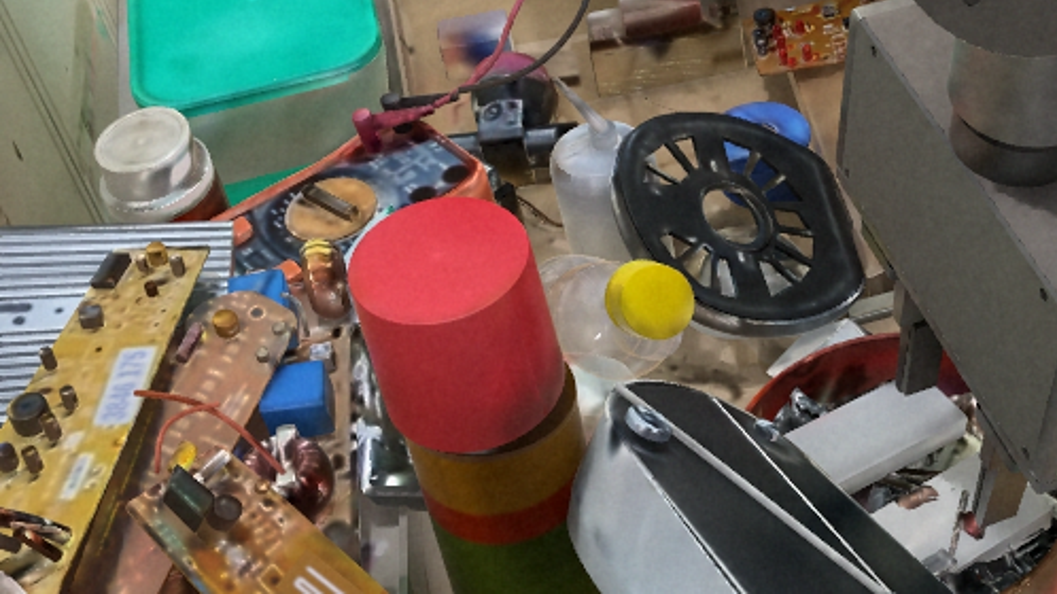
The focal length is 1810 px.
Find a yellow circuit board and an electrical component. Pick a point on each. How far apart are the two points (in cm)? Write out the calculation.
Yellow circuit board: at (49, 435), depth ≈ 61.7 cm
Electrical component: at (633, 39), depth ≈ 98.9 cm
Offset across the image ≈ 23.8 cm
Depth offset = 98.9 − 61.7 = 37.2 cm
Straight-line distance = √(offset across the image² + depth offset²) = √(23.8² + 37.2²) = 44.2 cm
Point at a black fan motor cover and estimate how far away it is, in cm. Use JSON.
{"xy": [809, 308], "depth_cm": 83.1}
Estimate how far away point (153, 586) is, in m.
0.602
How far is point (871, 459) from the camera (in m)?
0.738
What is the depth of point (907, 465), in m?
0.770
